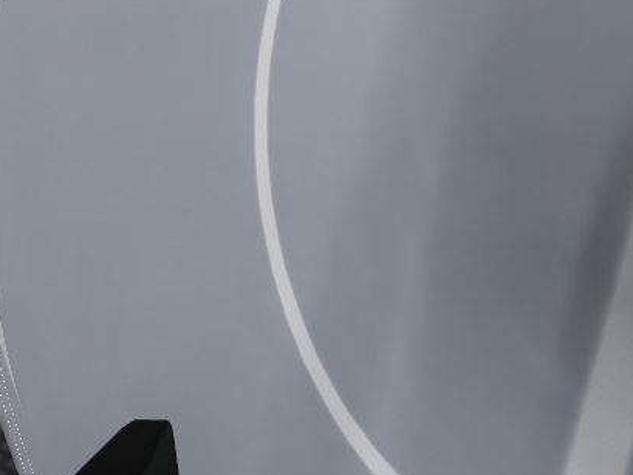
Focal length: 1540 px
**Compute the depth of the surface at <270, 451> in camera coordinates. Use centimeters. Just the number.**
17.6

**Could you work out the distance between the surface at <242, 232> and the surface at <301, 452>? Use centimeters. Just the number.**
2.6

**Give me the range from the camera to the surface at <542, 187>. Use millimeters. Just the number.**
182

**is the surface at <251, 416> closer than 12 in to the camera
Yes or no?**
Yes.

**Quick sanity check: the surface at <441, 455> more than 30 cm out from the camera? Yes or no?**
No.

